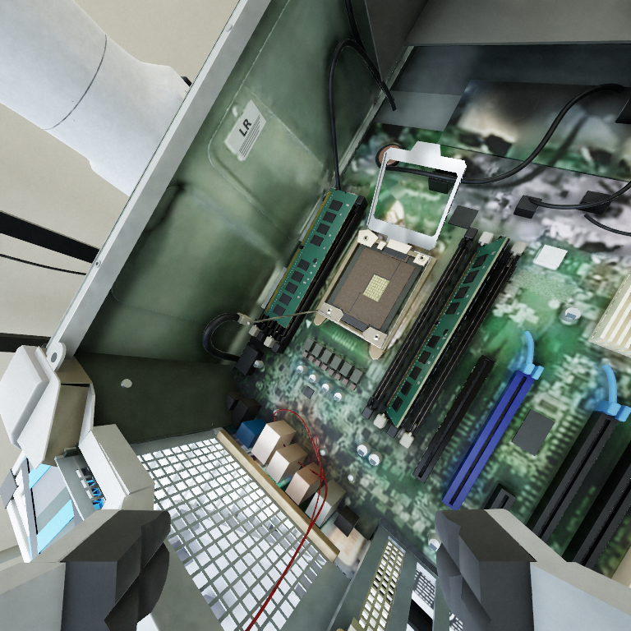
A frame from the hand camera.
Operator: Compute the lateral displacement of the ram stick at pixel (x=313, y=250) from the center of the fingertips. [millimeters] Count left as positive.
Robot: -1
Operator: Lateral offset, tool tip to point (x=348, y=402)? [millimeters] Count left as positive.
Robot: -30
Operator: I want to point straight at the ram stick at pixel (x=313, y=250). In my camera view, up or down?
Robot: up
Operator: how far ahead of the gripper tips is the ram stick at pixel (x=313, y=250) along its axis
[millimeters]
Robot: 179
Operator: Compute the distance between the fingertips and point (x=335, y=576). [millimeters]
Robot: 132
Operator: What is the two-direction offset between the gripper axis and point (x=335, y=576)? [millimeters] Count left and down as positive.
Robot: (-14, 86)
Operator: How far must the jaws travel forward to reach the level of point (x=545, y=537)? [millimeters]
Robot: 93
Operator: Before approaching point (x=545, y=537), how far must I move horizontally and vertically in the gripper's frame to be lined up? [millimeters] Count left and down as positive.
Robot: (-128, 62)
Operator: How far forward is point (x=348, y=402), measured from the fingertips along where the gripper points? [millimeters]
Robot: 160
